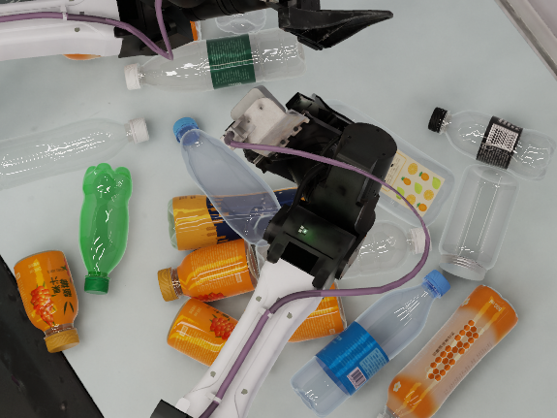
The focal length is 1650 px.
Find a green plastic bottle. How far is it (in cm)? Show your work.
Location: (108, 231)
Edge pixels: (98, 280), (109, 164)
Size in pixels = √((109 - 98)² + (280 - 164)²) = 117 px
Real size ≈ 14.3 cm
Distance from the camera = focal length · real size / size in pixels = 1650 · 14.3 / 117 = 201.7 cm
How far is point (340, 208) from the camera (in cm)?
164.6
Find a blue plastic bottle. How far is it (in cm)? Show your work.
Location: (410, 317)
Edge pixels: (303, 402), (435, 283)
Size in pixels = √((435 - 303)² + (402 - 283)²) = 178 px
Real size ≈ 21.6 cm
Distance from the camera = focal length · real size / size in pixels = 1650 · 21.6 / 178 = 200.2 cm
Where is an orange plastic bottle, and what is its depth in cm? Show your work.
Location: (46, 267)
Edge pixels: (36, 253), (61, 334)
Size in pixels = √((61 - 36)² + (334 - 253)²) = 85 px
Real size ≈ 10.3 cm
Distance from the camera = focal length · real size / size in pixels = 1650 · 10.3 / 85 = 199.9 cm
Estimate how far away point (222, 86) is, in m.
2.083
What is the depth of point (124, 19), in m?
1.710
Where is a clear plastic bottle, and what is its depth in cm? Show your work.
Location: (481, 136)
Edge pixels: (439, 121), (551, 162)
Size in pixels = √((551 - 439)² + (162 - 121)²) = 119 px
Real size ≈ 14.5 cm
Distance from the camera = focal length · real size / size in pixels = 1650 · 14.5 / 119 = 201.1 cm
